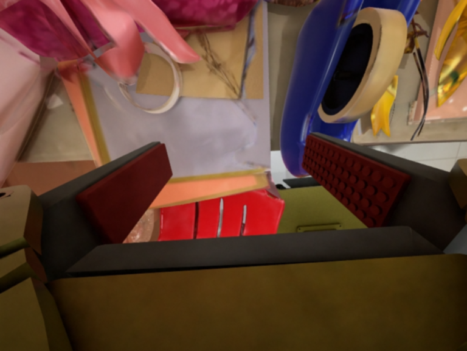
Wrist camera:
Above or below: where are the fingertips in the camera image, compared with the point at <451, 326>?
above
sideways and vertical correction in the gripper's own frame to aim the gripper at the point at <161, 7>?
left by 74 mm and up by 120 mm
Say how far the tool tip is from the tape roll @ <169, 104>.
approx 161 mm
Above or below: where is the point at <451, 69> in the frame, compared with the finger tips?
above
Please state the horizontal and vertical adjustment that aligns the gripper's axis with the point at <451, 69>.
right by 295 mm and up by 68 mm
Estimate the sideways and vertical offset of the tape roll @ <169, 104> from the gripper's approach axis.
left by 87 mm and up by 26 mm
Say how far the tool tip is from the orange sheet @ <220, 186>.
approx 161 mm
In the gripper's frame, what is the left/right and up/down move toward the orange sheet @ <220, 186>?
left by 20 mm and down by 103 mm
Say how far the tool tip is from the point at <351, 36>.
approx 162 mm
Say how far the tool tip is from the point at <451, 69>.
approx 329 mm
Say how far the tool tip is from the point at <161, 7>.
approx 186 mm
